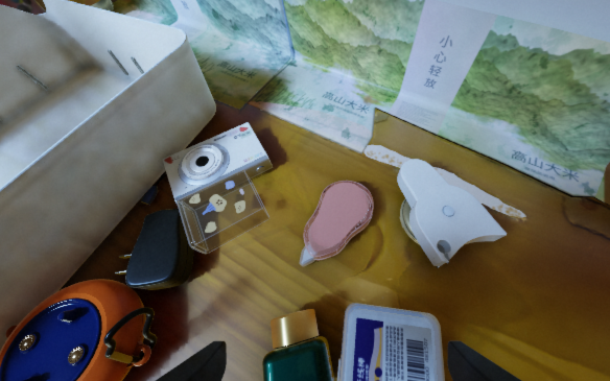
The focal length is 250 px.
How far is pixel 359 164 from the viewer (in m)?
0.25

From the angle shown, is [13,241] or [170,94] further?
[170,94]

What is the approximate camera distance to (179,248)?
21.1cm

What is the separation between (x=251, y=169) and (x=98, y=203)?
0.399 ft

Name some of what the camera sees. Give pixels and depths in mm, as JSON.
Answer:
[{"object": "orange-rimmed blue disc", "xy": [86, 359], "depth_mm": 176}, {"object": "black power adapter", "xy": [158, 237], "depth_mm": 216}, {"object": "green square bottle", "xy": [312, 379], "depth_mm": 147}, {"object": "white plastic gadget", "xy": [438, 227], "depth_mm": 175}]

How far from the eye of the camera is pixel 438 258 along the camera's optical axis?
0.553 ft

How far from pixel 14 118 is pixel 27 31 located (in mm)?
105

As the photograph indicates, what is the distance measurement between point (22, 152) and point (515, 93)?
0.53 metres

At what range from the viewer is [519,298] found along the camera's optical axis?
0.18 metres

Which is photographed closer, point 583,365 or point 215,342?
point 215,342

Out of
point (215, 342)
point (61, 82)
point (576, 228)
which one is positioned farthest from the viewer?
point (61, 82)

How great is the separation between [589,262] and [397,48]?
0.26 m

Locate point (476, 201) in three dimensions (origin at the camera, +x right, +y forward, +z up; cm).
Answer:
(13.7, 17.8, -0.8)

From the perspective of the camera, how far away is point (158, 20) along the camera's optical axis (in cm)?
41.7

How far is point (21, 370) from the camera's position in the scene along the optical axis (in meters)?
0.18

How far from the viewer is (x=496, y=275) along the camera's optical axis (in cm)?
18.8

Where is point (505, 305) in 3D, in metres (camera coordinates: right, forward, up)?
(0.156, 0.179, -0.087)

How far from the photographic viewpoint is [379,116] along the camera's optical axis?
0.902ft
